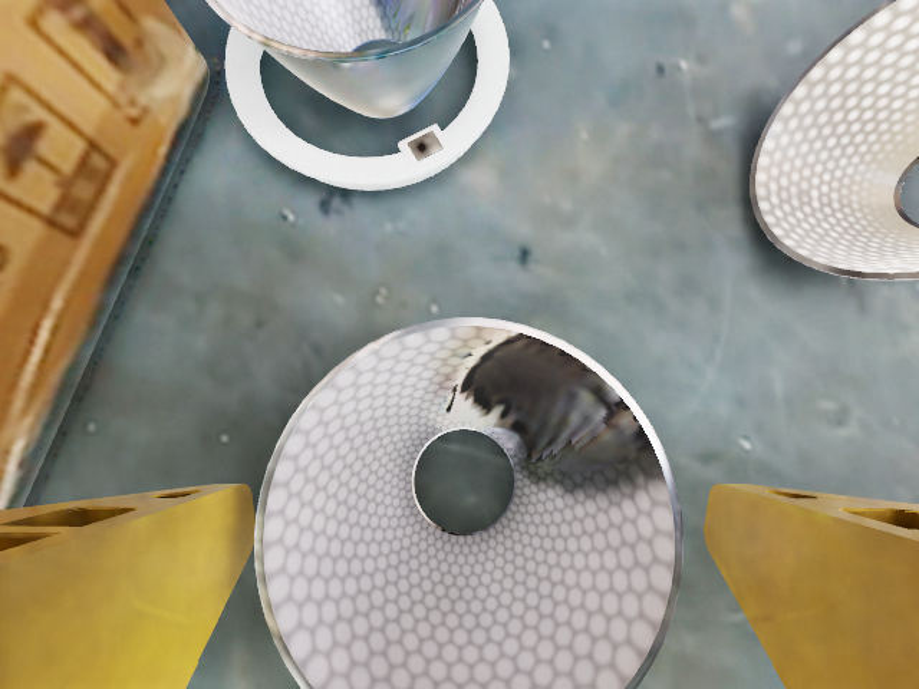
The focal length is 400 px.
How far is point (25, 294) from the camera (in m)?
0.094
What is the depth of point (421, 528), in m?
0.109
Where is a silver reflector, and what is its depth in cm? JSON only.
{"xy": [570, 620], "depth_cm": 8.1}
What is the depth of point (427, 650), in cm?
8.2
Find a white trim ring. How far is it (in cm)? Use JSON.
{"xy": [290, 150], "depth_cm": 11.9}
